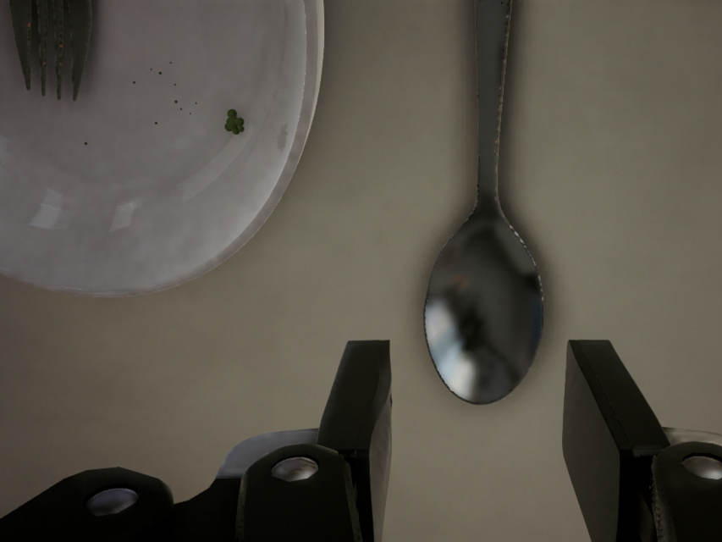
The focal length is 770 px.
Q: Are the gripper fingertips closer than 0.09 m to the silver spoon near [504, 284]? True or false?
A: False.
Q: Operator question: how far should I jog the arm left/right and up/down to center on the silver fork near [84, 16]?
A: Left by 0.118 m; up by 0.063 m.
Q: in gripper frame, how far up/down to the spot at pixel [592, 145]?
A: Up by 0.026 m.
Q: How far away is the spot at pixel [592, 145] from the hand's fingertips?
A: 0.125 m.
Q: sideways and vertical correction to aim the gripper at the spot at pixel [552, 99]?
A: Right by 0.028 m; up by 0.039 m.
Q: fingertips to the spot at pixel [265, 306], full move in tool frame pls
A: Left by 0.072 m; down by 0.042 m; forward by 0.158 m.
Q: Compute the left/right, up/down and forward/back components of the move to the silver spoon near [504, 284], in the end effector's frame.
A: Right by 0.016 m; down by 0.023 m; forward by 0.128 m.
